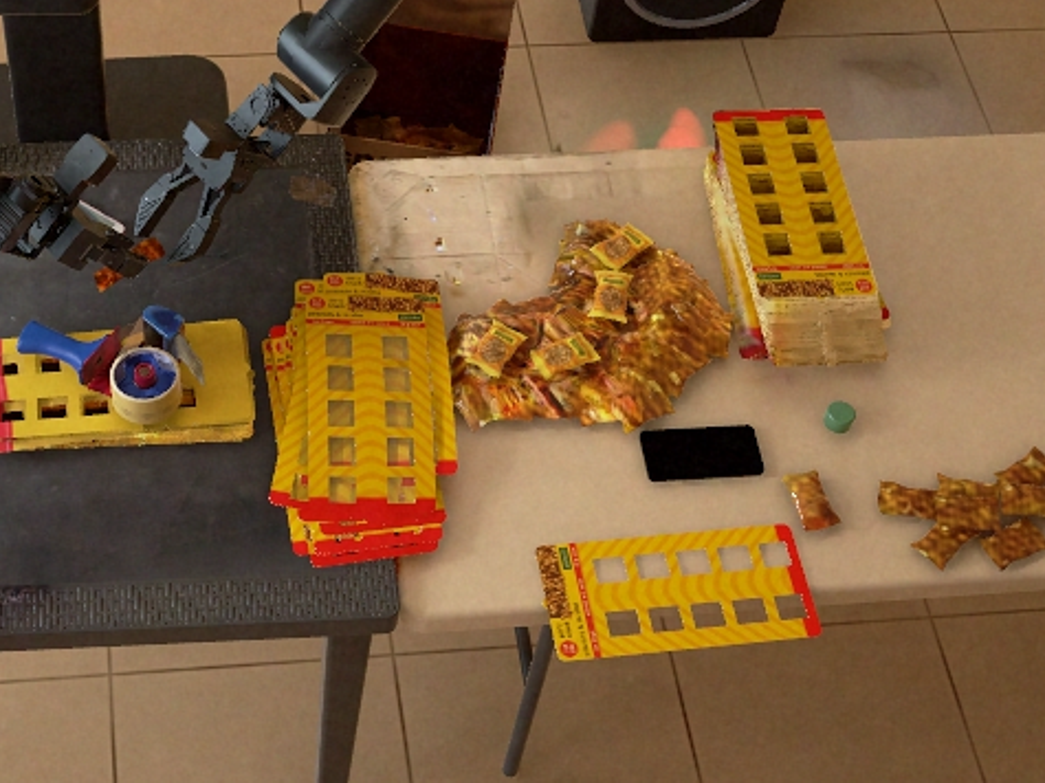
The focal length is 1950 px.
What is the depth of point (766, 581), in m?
2.452
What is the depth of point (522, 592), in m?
2.427
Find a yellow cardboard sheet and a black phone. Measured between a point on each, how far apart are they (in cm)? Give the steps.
Yellow cardboard sheet: pixel (232, 396), depth: about 252.0 cm
Black phone: pixel (687, 451), depth: about 255.5 cm
Difference across the image: about 60.0 cm
Depth difference = 255.5 - 252.0 = 3.5 cm
Straight-line distance = sqrt(difference across the image^2 + depth difference^2) = sqrt(60.0^2 + 3.5^2) = 60.1 cm
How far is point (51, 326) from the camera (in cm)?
261.3
